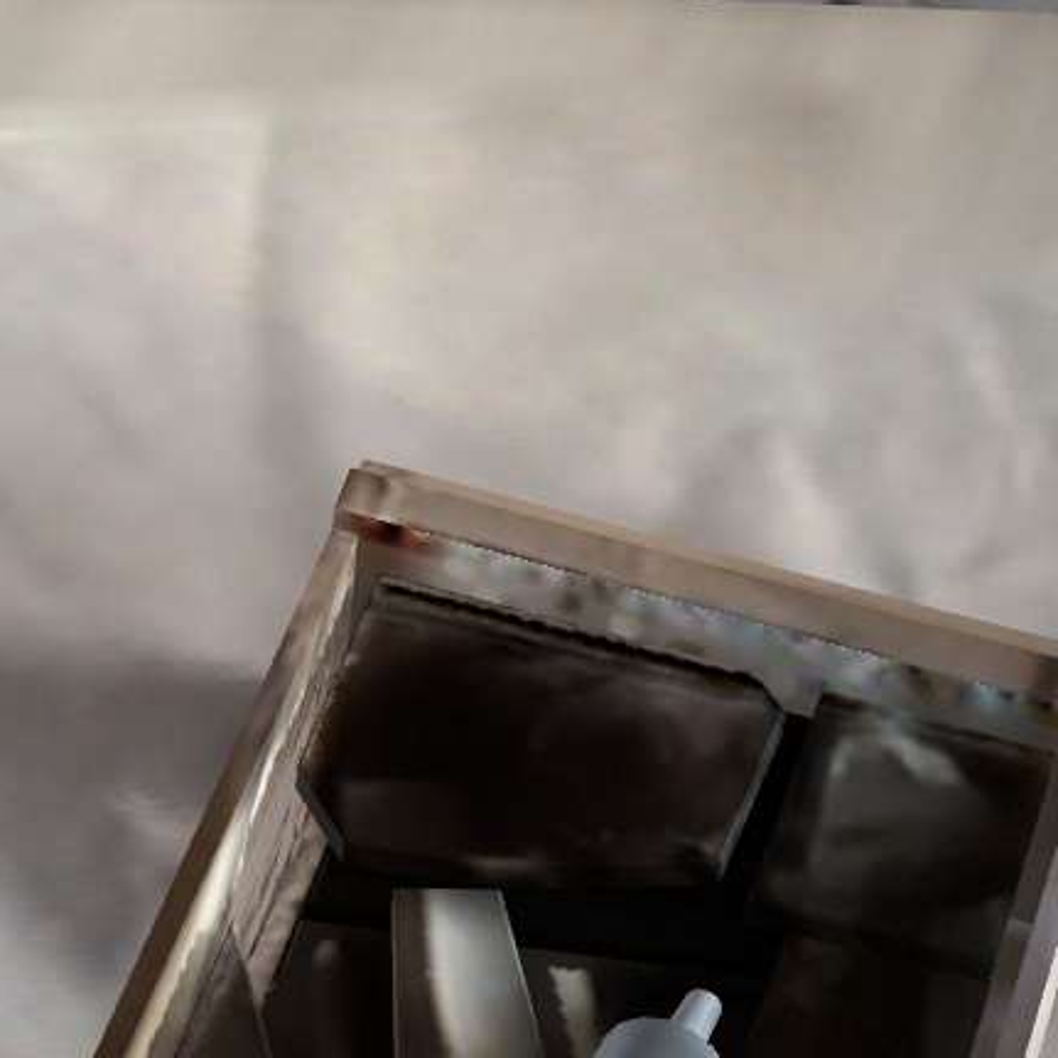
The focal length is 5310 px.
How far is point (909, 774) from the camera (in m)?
0.598
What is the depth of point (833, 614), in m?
0.607
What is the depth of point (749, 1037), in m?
0.565
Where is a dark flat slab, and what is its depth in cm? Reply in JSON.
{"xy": [867, 838], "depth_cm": 58.9}
